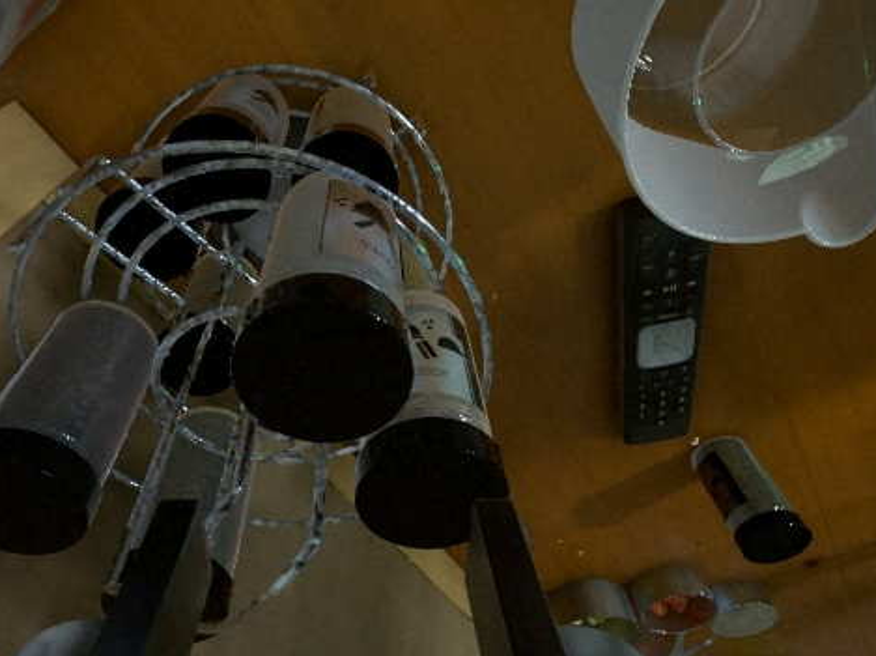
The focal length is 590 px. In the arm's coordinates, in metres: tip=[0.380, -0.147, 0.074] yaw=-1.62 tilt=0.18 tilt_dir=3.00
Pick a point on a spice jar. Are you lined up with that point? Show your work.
Spice jar: at (90, 374)
Going straight down, the gripper lands at: (344, 400)
Gap right in the picture ≈ -0.088 m
Gap up in the picture ≈ -0.028 m (as if seen from straight overhead; perspective puts the point's pixel above the landing spot)
Picture right, in the arm's axes = (cos(yaw), sin(yaw)) = (cos(-1.62), sin(-1.62)) = (-0.049, -0.999)
Picture up, in the arm's axes = (-sin(yaw), cos(yaw)) = (0.999, -0.049)
Move = gap right × picture right + gap up × picture up = -0.088 × (-0.049, -0.999) + (-0.028) × (0.999, -0.049) = (-0.024, 0.089) m
Goal = tip + move = (0.380, -0.147) + (-0.024, 0.089) = (0.356, -0.058) m
Distance to move = √((-0.024)² + 0.089²) = 0.092 m
Lined up (within 0.02 m)? 0.092 ≥ 0.02, so no
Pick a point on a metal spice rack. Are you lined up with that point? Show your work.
Metal spice rack: at (247, 232)
Going straight down, the gripper lands at: (344, 400)
Gap right in the picture ≈ -0.066 m
Gap up in the picture ≈ -0.057 m (as if seen from straight overhead; perspective puts the point's pixel above the landing spot)
Picture right, in the arm's axes = (cos(yaw), sin(yaw)) = (cos(-1.62), sin(-1.62)) = (-0.049, -0.999)
Picture up, in the arm's axes = (-sin(yaw), cos(yaw)) = (0.999, -0.049)
Move = gap right × picture right + gap up × picture up = -0.066 × (-0.049, -0.999) + (-0.057) × (0.999, -0.049) = (-0.054, 0.069) m
Goal = tip + move = (0.380, -0.147) + (-0.054, 0.069) = (0.326, -0.078) m
Distance to move = √((-0.054)² + 0.069²) = 0.088 m
Lined up (within 0.02 m)? 0.088 ≥ 0.02, so no
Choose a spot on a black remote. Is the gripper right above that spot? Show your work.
Black remote: at (667, 271)
Going straight down, the gripper lands at: (344, 400)
Gap right in the picture ≈ 0.187 m
Gap up in the picture ≈ -0.072 m (as if seen from straight overhead; perspective puts the point's pixel above the landing spot)
Picture right, in the arm's axes = (cos(yaw), sin(yaw)) = (cos(-1.62), sin(-1.62)) = (-0.049, -0.999)
Picture up, in the arm's axes = (-sin(yaw), cos(yaw)) = (0.999, -0.049)
Move = gap right × picture right + gap up × picture up = 0.187 × (-0.049, -0.999) + (-0.072) × (0.999, -0.049) = (-0.081, -0.183) m
Goal = tip + move = (0.380, -0.147) + (-0.081, -0.183) = (0.299, -0.330) m
Distance to move = √((-0.081)² + (-0.183)²) = 0.200 m
Lined up (within 0.02 m)? 0.200 ≥ 0.02, so no
